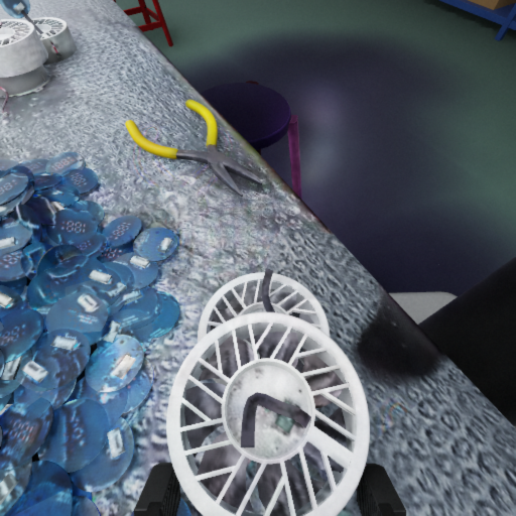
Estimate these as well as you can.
1. Could you tell me the side and height adjustment to line the gripper up with the yellow handled pliers located at (219, 168)? I need it in mm.
Left: 39mm and up: 137mm
2. If the hand keeps moving straight where it points, how far until the fingertips are level with the yellow handled pliers located at (219, 168)? I need it in mm.
About 177mm
